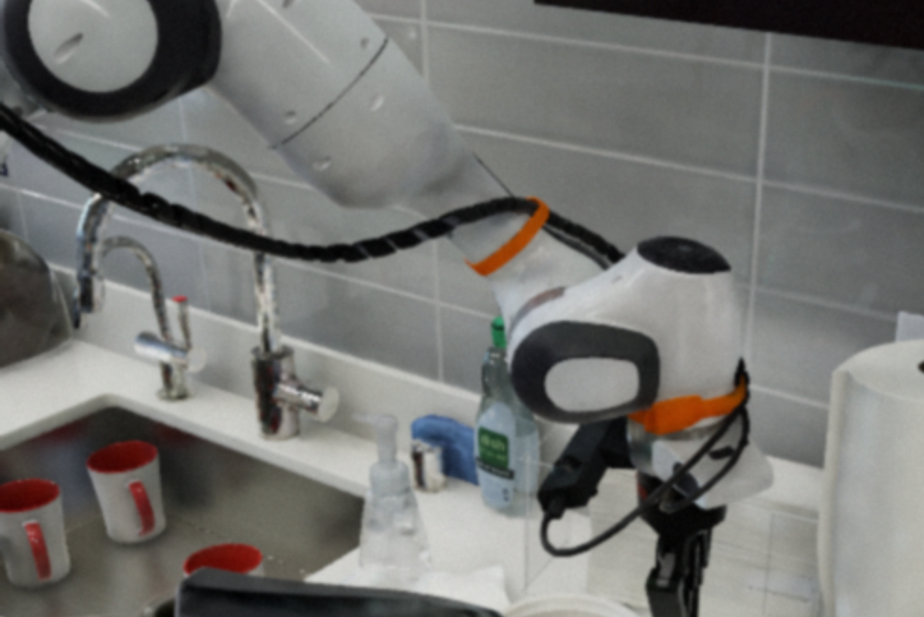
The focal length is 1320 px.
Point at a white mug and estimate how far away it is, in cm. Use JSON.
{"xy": [134, 473], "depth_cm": 171.9}
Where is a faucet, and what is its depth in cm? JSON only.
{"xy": [163, 154], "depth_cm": 142.9}
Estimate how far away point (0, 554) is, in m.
1.720
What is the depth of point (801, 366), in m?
1.278
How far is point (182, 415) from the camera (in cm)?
172.6
